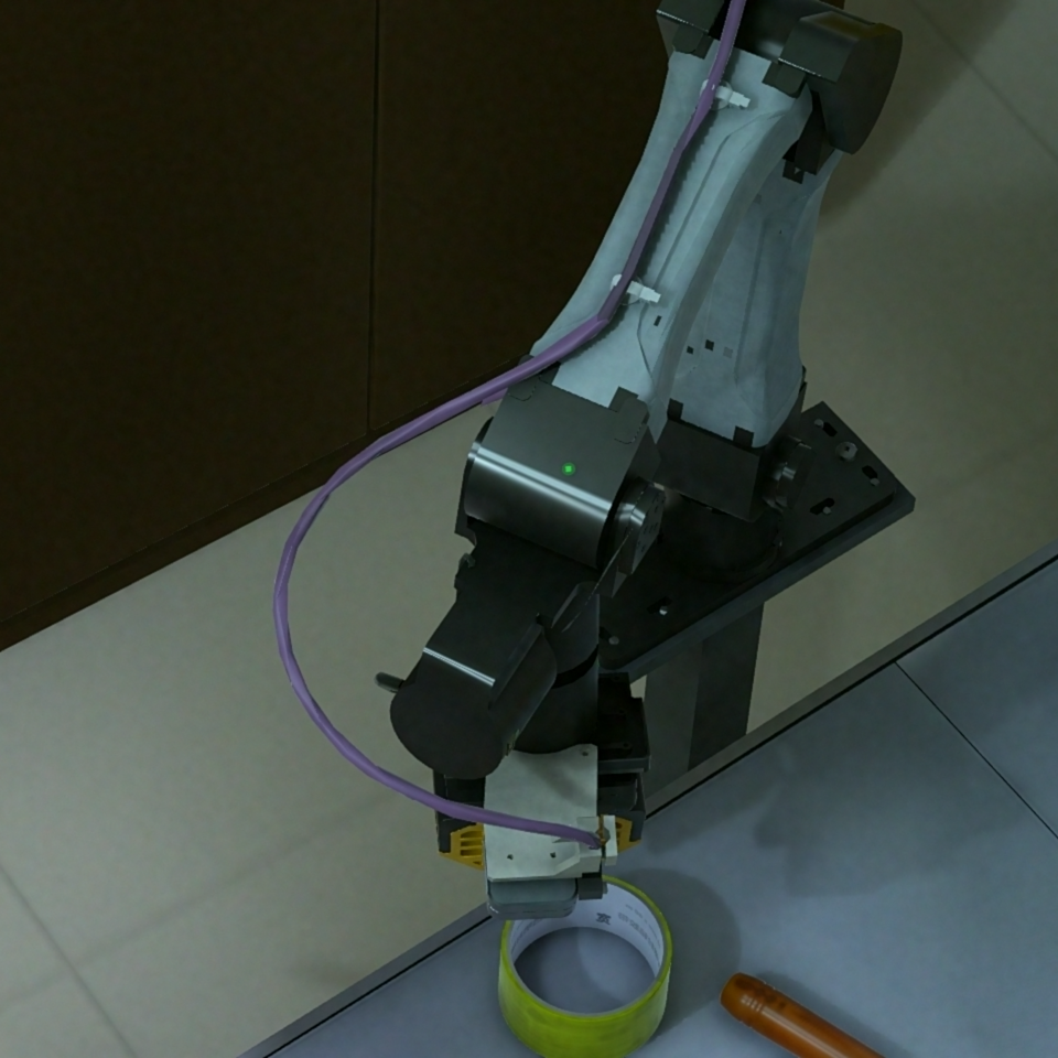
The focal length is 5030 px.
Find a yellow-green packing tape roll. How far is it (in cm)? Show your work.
Pixel: (628, 906)
Endpoints: (500, 966), (669, 966)
Size in pixels = 669 - 500 = 169 px
True size ~ 8.4 cm
Depth = focal length * true size / size in pixels = 5030 * 8.4 / 169 = 250.0 cm
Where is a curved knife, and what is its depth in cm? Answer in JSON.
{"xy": [736, 995], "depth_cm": 251.2}
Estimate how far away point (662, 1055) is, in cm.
251.5
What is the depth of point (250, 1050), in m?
2.500
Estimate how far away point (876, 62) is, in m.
2.350
